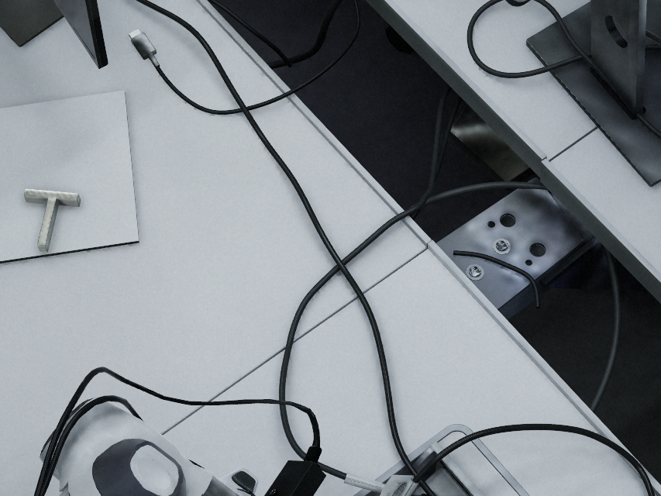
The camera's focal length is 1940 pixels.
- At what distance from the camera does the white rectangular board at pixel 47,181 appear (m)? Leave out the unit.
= 2.10
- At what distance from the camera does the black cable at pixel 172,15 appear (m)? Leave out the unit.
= 2.18
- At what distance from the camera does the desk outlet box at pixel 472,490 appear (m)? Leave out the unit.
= 1.89
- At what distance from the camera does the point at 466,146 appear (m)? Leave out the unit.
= 2.25
